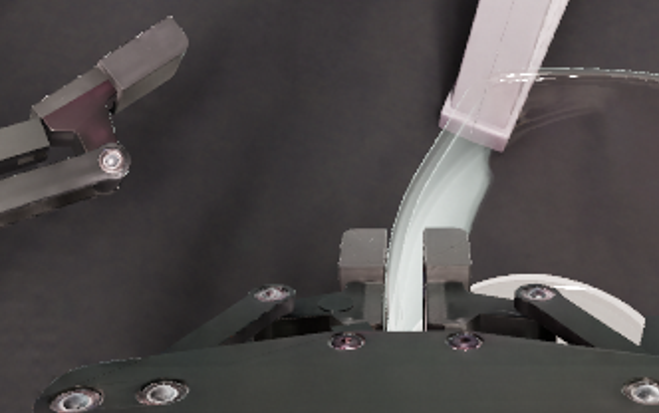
Q: 0.15 metres — is the spot at pixel (141, 161) closer than that to the camera?
A: No
Q: What's the 3D distance the spot at pixel (554, 58) to the spot at pixel (112, 6) (m)? Reply in plain English.
A: Looks like 0.168 metres.
Q: How far apart are the spot at pixel (340, 388) and the spot at pixel (332, 30) in real space, point to point (m)? Reply in plain English.
A: About 0.267 metres, straight-line.
Q: Please tell me the depth of the spot at pixel (388, 207) as seen from the camera. Report lengths in m. Reply in plain English.
A: Estimated at 0.346 metres.
Q: Ranking the spot at pixel (340, 388) and the spot at pixel (554, 58) by distance from the camera, which comes out farther? Reply in plain English.
A: The farther one is the spot at pixel (554, 58).
Q: Less than 0.17 metres between the lens and the spot at pixel (308, 165)?
A: No
